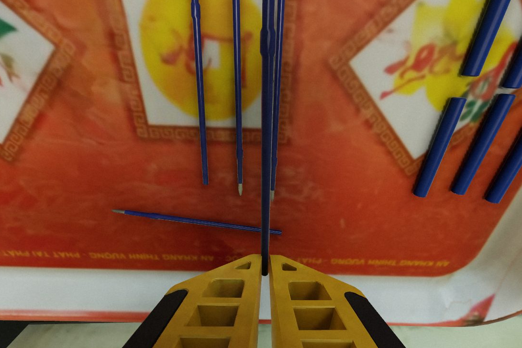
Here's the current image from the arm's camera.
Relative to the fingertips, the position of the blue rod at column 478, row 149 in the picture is higher.
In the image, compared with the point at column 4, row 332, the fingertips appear higher.
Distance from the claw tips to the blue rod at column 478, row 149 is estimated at 0.127 metres.
